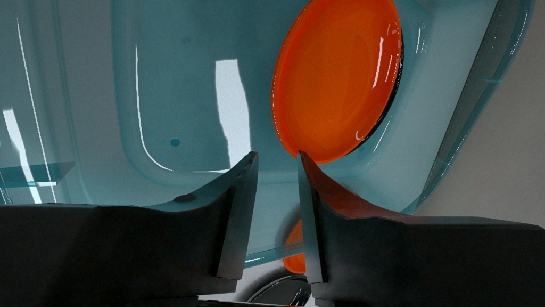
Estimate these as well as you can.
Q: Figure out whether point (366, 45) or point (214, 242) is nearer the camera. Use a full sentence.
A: Between point (214, 242) and point (366, 45), the lens is nearest to point (214, 242).
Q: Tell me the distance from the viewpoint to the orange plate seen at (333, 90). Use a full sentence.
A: In camera coordinates, the orange plate seen at (333, 90) has a depth of 0.197 meters.
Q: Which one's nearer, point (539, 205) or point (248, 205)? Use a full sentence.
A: In the depth comparison of point (539, 205) and point (248, 205), the closer one is point (248, 205).
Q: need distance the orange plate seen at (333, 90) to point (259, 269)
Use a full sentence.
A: In the real scene, the orange plate seen at (333, 90) and point (259, 269) are separated by 0.261 meters, point to point.
